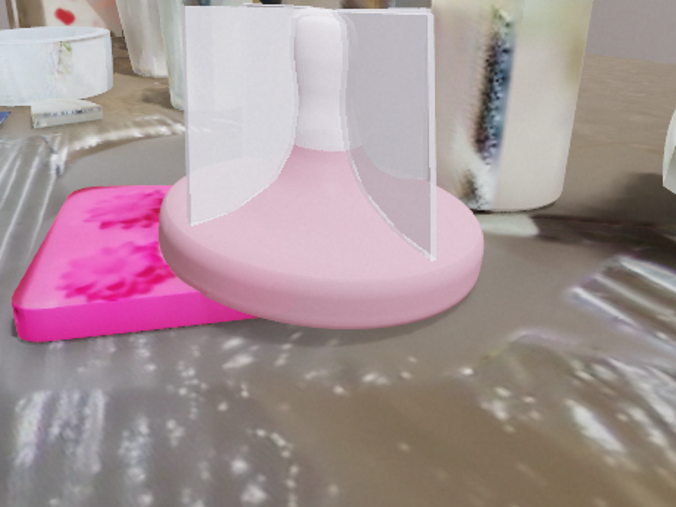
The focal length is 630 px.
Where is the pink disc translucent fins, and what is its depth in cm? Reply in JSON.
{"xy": [259, 229], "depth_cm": 15.7}
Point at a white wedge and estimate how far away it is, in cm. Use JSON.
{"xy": [53, 112], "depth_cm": 34.2}
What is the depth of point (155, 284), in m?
0.159
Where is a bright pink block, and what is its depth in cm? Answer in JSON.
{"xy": [78, 265], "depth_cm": 17.0}
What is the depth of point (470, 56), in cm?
20.7
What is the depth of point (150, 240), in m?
0.184
